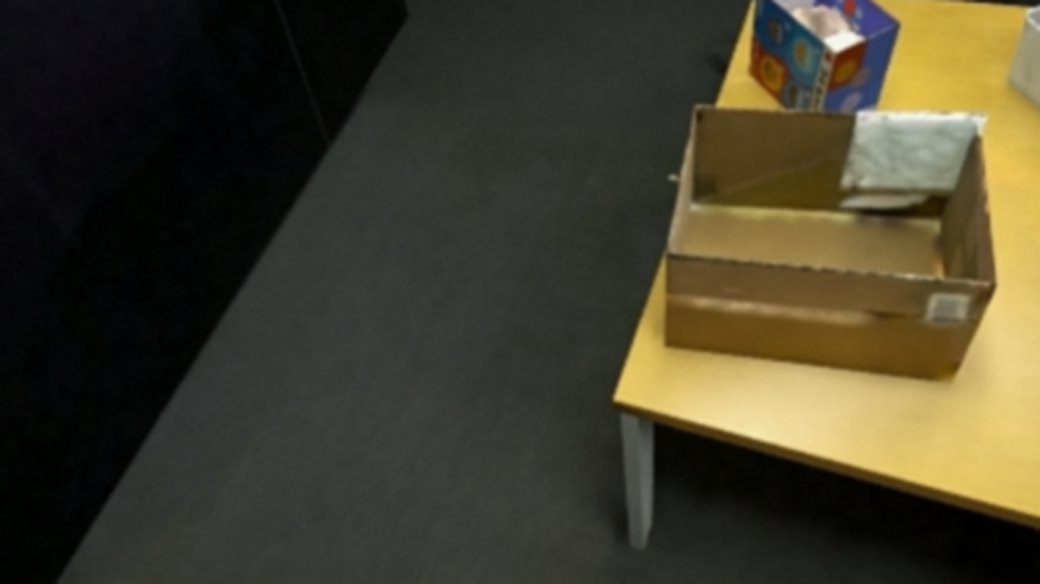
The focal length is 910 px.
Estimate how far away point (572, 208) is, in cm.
288.7
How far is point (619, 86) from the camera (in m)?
3.20
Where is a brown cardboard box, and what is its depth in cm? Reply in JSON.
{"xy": [791, 260], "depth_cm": 172.4}
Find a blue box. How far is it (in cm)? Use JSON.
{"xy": [781, 63], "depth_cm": 190.9}
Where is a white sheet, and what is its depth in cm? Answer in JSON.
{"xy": [891, 150], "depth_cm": 159.9}
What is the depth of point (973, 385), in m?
1.51
